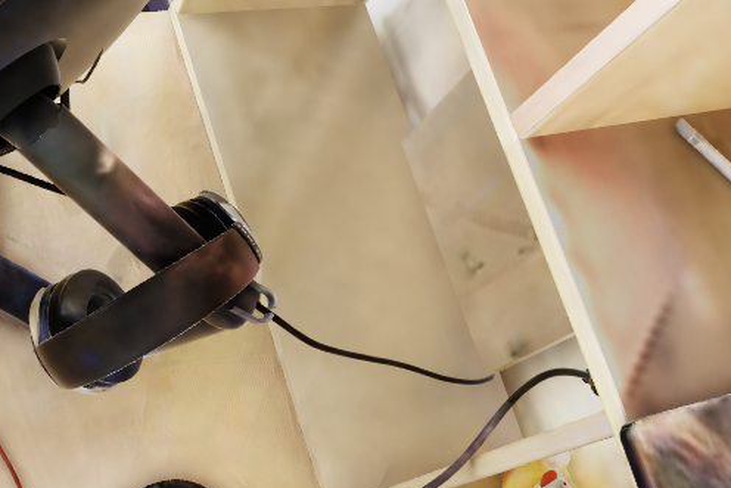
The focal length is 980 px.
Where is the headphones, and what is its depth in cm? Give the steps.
Location: (67, 339)
Opposite edges: (38, 363), (251, 230)
Size in pixels = √((251 - 38)² + (363 - 230)²) = 251 px
Physical size ≈ 18.7 cm
Depth = focal length · physical size / size in pixels = 980 · 18.7 / 251 = 73.0 cm
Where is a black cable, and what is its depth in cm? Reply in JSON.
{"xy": [416, 369], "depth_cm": 94.7}
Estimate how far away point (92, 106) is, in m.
1.056
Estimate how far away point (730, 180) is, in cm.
69.9
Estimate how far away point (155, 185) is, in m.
1.056
